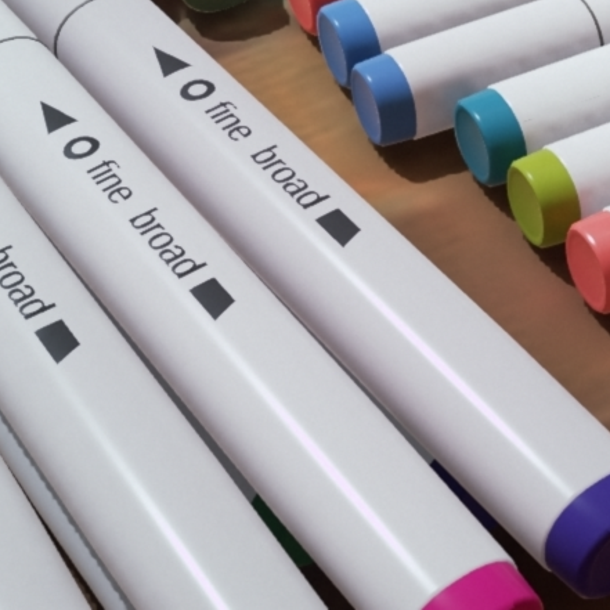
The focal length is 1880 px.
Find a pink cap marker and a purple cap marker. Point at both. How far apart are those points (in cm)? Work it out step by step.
Pink cap marker: pixel (256, 389), depth: about 20.7 cm
Purple cap marker: pixel (476, 376), depth: about 20.8 cm
Difference in the image plane: about 2.4 cm
Depth difference = 20.8 - 20.7 = 0.1 cm
Total distance = sqrt(difference in the image plane^2 + depth difference^2) = sqrt(2.4^2 + 0.1^2) = 2.4 cm
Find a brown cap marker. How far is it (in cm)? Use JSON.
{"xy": [122, 462], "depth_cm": 19.9}
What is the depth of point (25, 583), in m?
0.188
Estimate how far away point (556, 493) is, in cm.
19.6
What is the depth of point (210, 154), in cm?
23.9
